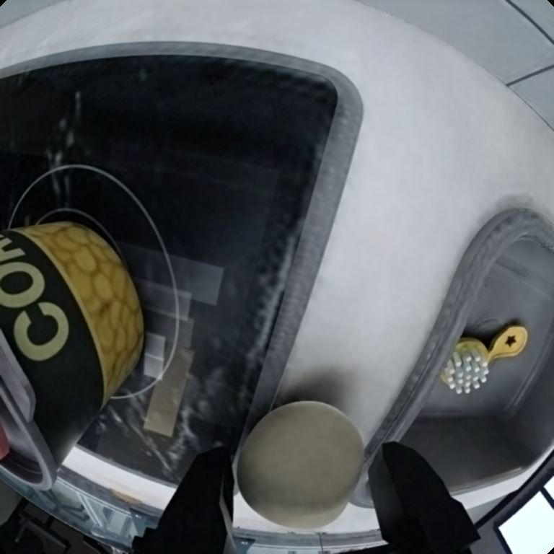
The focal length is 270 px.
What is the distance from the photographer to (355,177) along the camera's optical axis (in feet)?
0.24

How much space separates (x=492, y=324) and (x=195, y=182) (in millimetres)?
222

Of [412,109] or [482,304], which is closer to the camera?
[412,109]

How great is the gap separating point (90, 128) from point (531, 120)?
172mm

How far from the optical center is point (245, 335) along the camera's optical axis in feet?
0.26

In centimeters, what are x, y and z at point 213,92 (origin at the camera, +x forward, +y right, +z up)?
(6.2, -1.8, 5.2)

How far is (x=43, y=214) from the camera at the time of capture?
6.9 centimetres

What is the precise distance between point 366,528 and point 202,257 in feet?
0.72

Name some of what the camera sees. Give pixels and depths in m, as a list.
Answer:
- yellow brush [473,352]: 0.141 m

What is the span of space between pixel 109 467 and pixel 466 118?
24.2 cm

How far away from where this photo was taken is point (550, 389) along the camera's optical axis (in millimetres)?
146

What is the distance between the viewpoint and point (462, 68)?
60 mm

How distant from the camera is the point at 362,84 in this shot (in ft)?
0.21

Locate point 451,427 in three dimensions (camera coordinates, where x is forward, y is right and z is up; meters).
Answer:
(0.179, 0.158, -0.136)

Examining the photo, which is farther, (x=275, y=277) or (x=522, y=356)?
(x=522, y=356)

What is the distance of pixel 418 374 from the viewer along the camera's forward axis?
8.6 centimetres

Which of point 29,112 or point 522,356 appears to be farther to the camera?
point 522,356

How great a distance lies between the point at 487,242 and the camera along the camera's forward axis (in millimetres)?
72
